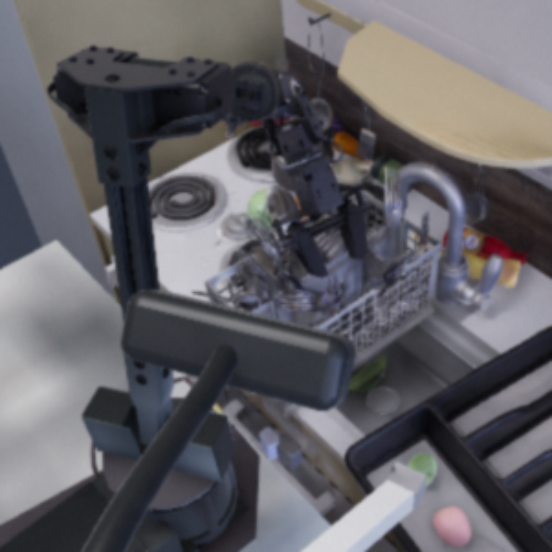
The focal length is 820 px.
Seen from the camera, of the tap spout seen at (435, 173) and pixel (325, 551) the further one is the tap spout seen at (435, 173).
The camera sees pixel (327, 334) at a depth of 337 mm.
Straight-line distance, the tap spout seen at (435, 173) to pixel (364, 145): 271 mm.
